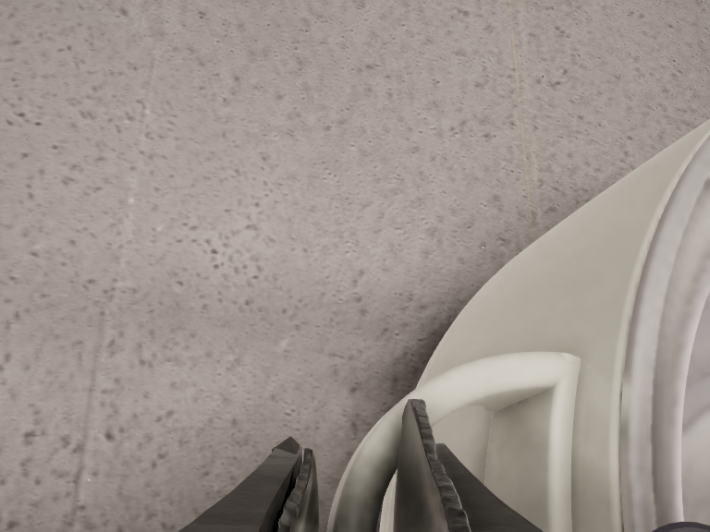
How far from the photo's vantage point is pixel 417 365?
0.867 ft

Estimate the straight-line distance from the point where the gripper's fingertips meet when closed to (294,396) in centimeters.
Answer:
13.5

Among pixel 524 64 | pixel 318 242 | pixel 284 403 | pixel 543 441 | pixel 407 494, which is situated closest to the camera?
pixel 407 494

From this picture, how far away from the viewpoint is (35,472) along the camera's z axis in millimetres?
218

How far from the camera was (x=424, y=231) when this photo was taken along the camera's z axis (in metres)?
0.287

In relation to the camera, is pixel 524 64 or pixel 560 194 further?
pixel 524 64

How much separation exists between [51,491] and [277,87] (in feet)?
0.537

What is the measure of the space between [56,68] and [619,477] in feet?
0.777

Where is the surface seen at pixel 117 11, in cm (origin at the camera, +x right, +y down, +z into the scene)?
(-8.9, -9.6, 28.6)

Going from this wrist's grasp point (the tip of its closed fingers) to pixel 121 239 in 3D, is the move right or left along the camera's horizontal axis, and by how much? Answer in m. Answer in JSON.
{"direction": "left", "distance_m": 0.078}

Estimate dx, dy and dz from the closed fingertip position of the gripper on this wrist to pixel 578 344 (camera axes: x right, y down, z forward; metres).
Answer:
(0.038, -0.021, 0.018)

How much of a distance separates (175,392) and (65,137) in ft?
0.318

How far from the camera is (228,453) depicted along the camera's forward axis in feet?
0.771

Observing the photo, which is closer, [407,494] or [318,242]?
[407,494]

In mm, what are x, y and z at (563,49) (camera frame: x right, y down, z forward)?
(95, -98, 346)

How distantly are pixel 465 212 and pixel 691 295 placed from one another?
16.3cm

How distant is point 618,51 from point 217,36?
187mm

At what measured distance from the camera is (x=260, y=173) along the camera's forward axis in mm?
276

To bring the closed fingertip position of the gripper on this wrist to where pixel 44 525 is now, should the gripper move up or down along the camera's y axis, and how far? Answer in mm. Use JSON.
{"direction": "down", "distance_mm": 38}

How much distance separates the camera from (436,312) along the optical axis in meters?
0.274

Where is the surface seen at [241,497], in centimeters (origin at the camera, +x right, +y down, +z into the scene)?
(-1.3, 2.6, 8.5)

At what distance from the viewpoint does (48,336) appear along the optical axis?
23.3 cm

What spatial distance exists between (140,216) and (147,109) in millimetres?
43

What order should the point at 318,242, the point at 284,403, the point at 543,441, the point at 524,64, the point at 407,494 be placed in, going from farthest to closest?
the point at 524,64 → the point at 318,242 → the point at 284,403 → the point at 543,441 → the point at 407,494

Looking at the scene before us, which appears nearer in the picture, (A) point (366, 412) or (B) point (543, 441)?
(B) point (543, 441)

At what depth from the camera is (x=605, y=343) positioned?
0.410ft

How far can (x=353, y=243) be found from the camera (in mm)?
276
